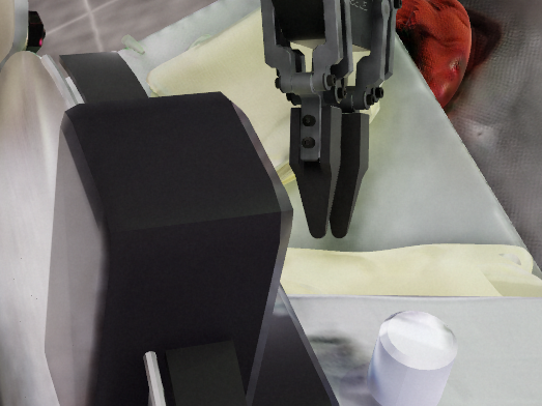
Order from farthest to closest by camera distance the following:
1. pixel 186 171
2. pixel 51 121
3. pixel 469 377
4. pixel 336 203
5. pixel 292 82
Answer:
pixel 336 203 → pixel 292 82 → pixel 469 377 → pixel 51 121 → pixel 186 171

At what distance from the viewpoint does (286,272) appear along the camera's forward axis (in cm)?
64.4

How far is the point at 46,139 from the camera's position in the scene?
1.372 ft

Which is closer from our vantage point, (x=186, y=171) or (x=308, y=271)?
(x=186, y=171)

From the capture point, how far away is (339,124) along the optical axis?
62.3 centimetres

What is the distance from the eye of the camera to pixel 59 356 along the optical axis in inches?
14.09

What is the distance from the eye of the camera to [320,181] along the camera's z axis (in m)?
0.621

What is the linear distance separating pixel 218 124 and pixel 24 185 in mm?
157

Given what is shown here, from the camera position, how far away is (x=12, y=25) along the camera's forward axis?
1.428ft

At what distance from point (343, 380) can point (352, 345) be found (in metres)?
0.015

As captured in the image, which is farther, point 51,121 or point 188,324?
point 51,121

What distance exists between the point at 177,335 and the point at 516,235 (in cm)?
34.4

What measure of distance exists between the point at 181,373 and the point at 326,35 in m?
0.304

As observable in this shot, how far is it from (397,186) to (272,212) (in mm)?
372

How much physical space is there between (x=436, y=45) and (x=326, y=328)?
44.8cm

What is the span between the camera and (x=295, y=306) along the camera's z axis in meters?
0.441

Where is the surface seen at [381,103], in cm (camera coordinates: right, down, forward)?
(5.8, -5.2, 70.8)

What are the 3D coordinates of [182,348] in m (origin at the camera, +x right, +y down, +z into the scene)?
(-0.021, 0.035, 0.326)

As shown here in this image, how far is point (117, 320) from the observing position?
31.2 centimetres

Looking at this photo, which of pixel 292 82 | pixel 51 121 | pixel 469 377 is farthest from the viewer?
pixel 292 82

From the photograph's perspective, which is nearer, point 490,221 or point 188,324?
point 188,324

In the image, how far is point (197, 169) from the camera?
31.2 cm

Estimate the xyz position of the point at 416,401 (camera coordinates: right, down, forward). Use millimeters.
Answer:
(44, 60, 414)
